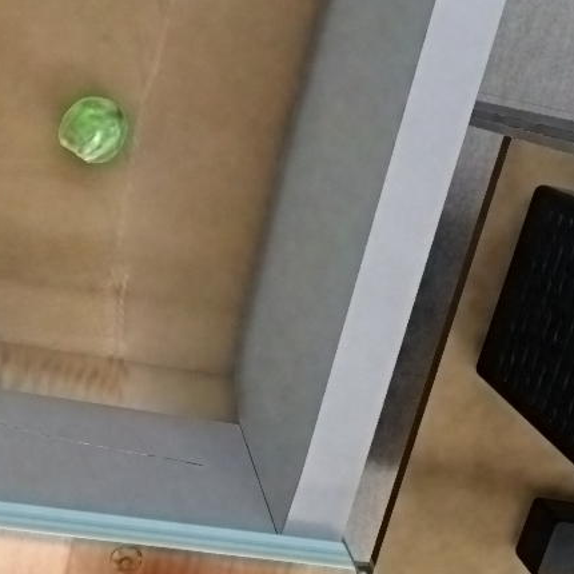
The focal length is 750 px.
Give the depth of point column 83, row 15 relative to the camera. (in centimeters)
It's roughly 25.7cm from the lens.
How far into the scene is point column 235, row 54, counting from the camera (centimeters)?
The camera is 27.6cm from point column 235, row 54.
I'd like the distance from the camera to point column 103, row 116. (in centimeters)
24.6cm or so.
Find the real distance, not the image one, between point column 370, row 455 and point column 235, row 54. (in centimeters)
About 65.7cm apart.
